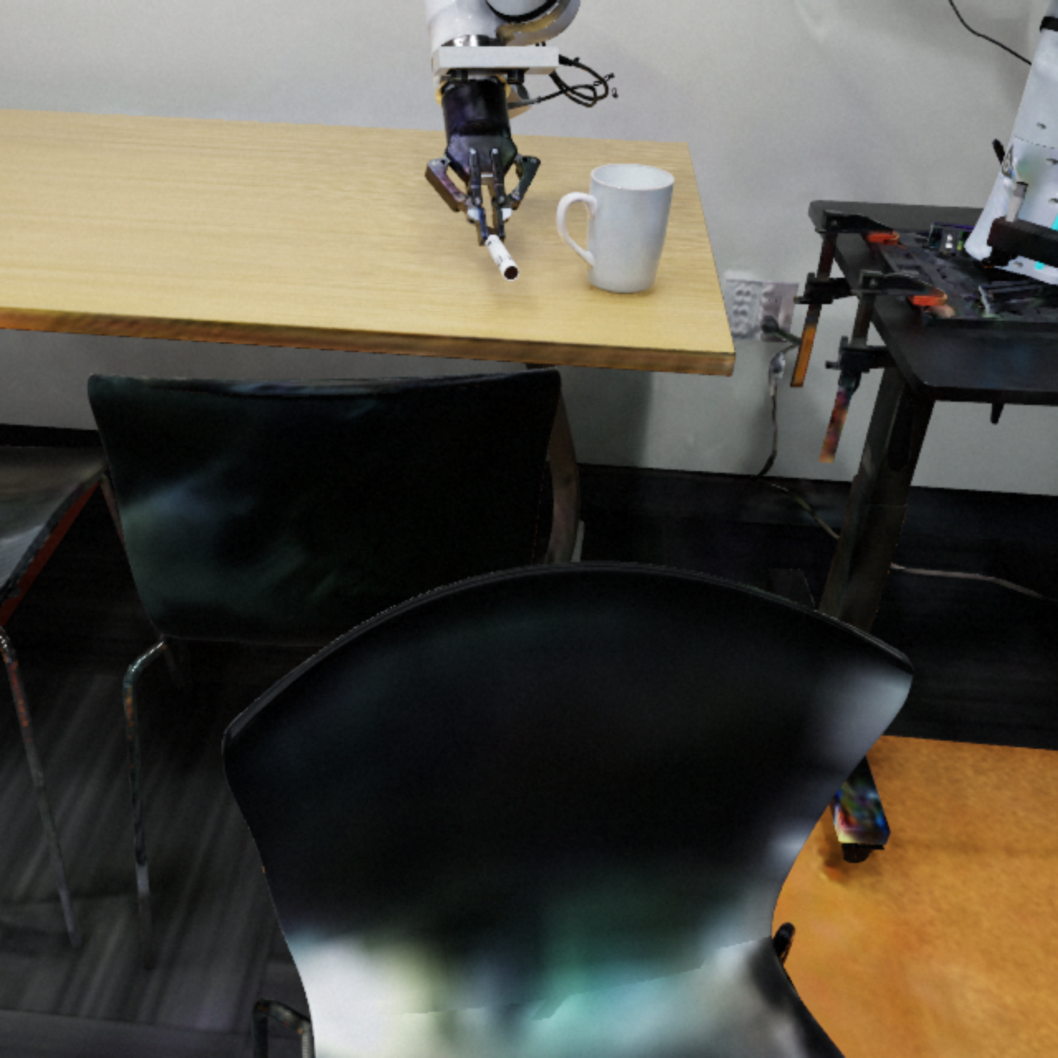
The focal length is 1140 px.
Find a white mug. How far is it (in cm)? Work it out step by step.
Location: (615, 190)
Opposite edges: (600, 290), (621, 163)
Apparent size = √((621 − 600)² + (290 − 163)²) = 129 px
Physical size ≈ 14.3 cm
Depth = focal length × physical size / apparent size = 1140 × 14.3 / 129 = 126.4 cm
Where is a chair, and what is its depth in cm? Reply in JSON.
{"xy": [361, 513], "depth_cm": 112.6}
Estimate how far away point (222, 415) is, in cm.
104.3
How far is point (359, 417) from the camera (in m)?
1.042
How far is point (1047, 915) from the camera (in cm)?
154.3
